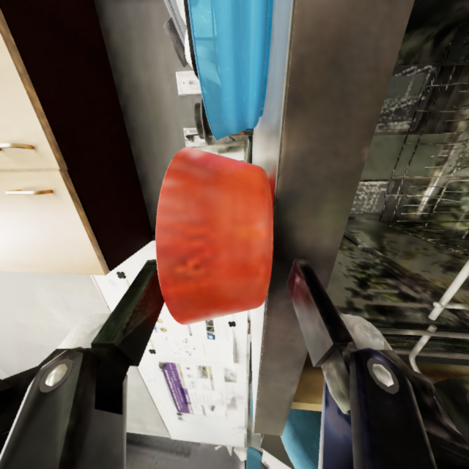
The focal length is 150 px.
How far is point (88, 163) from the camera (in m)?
0.464
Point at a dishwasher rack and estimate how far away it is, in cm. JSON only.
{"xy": [437, 231], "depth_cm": 49.2}
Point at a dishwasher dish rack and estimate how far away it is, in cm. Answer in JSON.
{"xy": [411, 332], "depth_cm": 14.5}
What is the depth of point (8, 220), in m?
0.465
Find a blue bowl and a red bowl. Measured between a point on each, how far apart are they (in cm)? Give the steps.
Blue bowl: pixel (223, 34), depth ≈ 9.0 cm
Red bowl: pixel (219, 198), depth ≈ 6.4 cm
Gap across the image ≈ 10.6 cm
Depth gap = 9.0 - 6.4 = 2.6 cm
Straight-line distance = √(gap across the image² + depth gap²) = √(10.6² + 2.6²) = 10.9 cm
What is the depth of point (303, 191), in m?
0.074
